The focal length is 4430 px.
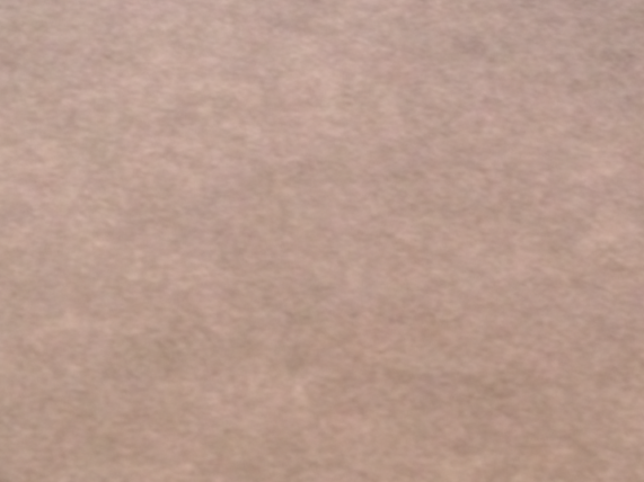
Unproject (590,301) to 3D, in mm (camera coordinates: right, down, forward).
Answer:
(264, 59, 4371)

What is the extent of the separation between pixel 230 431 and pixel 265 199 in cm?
38.2

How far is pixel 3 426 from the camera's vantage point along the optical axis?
13.490 feet

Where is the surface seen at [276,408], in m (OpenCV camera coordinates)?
(-0.043, 0.158, 4.178)

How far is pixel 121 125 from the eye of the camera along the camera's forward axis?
4532mm

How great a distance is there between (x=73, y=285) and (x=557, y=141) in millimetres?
585

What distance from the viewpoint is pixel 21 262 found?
14.180 ft

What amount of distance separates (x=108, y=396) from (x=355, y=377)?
0.242 meters

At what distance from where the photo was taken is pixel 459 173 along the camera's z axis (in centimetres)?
452.6

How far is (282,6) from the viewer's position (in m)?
4.748

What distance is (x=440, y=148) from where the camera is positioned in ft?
14.963

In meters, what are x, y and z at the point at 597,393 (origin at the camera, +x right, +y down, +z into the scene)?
(0.263, 0.146, 4.250)

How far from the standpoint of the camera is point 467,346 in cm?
428.9

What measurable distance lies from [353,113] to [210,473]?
0.630 metres

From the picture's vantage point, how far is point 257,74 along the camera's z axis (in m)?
4.635

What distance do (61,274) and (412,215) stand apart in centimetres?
37.8

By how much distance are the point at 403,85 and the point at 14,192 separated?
47.0 centimetres

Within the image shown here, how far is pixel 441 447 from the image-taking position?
13.636 feet
